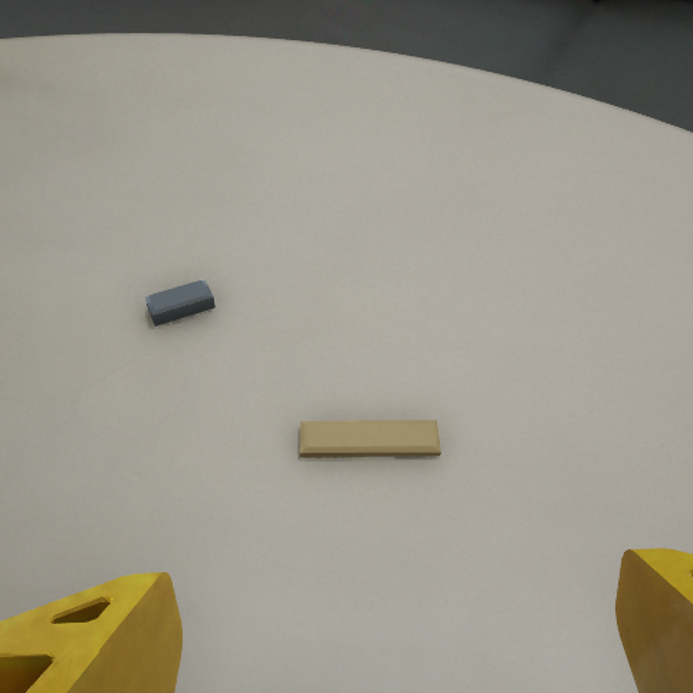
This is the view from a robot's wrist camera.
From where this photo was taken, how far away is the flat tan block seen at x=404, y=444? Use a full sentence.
The camera sees the flat tan block seen at x=404, y=444 at a depth of 0.196 meters.
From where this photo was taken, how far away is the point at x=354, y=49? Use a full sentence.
The camera sees the point at x=354, y=49 at a depth of 0.340 meters.
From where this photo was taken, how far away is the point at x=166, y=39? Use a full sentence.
The camera sees the point at x=166, y=39 at a depth of 0.337 meters.
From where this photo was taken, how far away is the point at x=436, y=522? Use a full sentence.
The camera sees the point at x=436, y=522 at a depth of 0.186 meters.
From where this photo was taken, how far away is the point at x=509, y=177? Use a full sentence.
The camera sees the point at x=509, y=177 at a depth of 0.282 meters.
